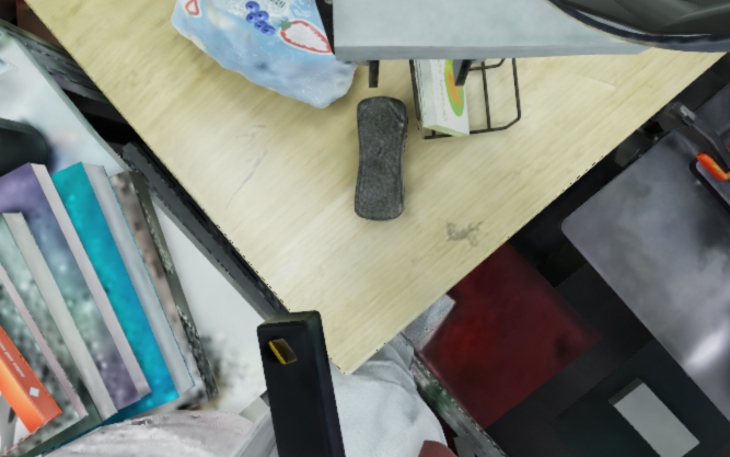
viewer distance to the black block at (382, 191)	49.1 centimeters
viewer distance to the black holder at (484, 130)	50.3 centimeters
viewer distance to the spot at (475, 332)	125.9 centimeters
